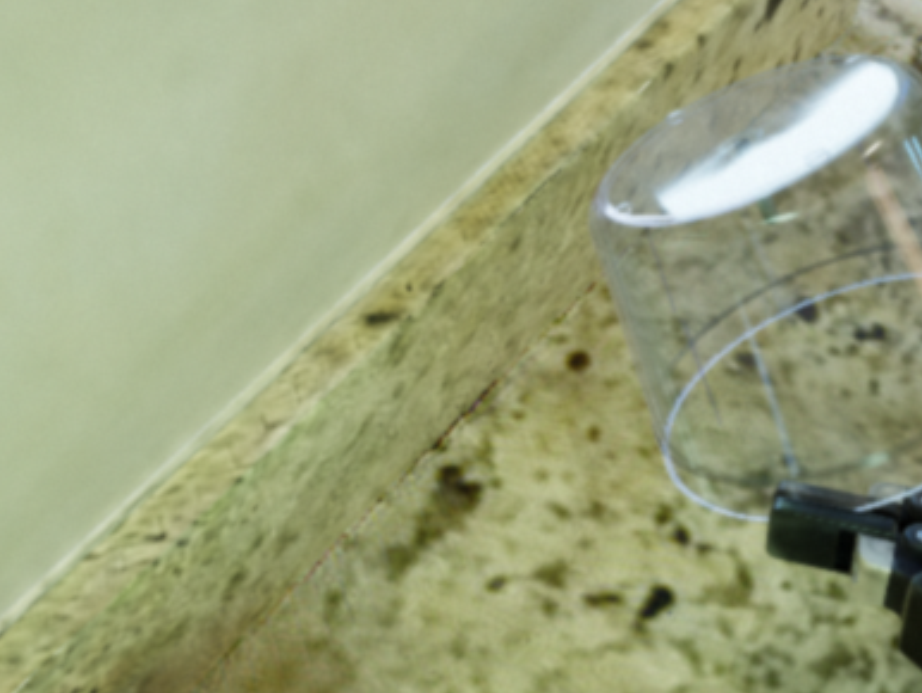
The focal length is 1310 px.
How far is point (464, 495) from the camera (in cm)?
52.4
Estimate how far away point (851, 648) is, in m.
0.48
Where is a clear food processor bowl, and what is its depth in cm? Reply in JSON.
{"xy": [765, 333], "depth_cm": 38.5}
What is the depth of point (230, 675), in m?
0.50
